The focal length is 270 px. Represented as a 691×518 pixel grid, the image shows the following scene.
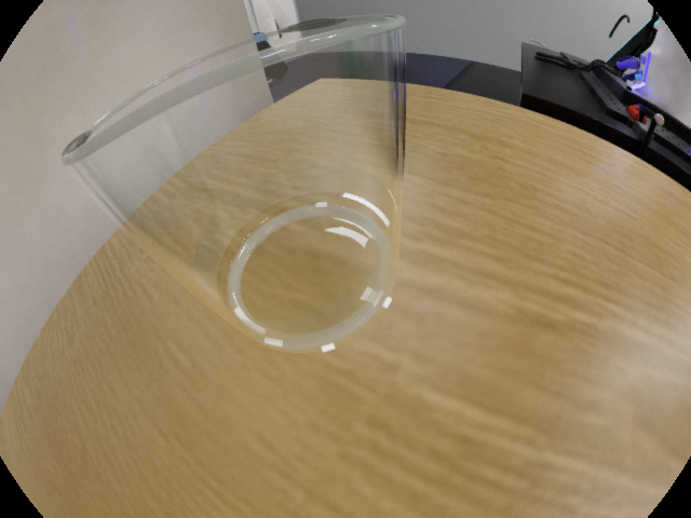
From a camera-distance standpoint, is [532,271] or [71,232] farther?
[71,232]

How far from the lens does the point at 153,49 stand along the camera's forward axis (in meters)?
0.167

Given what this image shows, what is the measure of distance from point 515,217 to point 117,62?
1.118 feet

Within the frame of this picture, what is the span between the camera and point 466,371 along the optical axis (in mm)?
80

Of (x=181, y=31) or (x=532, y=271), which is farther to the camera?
(x=181, y=31)

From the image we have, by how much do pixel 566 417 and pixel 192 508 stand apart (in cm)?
13.6

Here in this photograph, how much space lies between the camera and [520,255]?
4.08 inches

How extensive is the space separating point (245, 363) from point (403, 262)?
0.074 meters

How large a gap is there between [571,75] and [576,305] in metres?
0.592

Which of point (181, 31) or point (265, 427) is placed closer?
point (265, 427)

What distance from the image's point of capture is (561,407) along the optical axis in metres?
0.064

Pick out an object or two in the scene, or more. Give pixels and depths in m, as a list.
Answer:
- glass cup (241,226): 0.038 m

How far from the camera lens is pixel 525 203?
0.121 m

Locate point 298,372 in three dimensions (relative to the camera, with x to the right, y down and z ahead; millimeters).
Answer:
(-16, 40, 89)

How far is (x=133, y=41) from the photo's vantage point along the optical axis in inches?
5.69

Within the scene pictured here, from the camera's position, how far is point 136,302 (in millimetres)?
119

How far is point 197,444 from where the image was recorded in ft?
0.245

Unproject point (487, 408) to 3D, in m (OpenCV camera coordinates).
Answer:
(0.046, 0.048, 0.071)
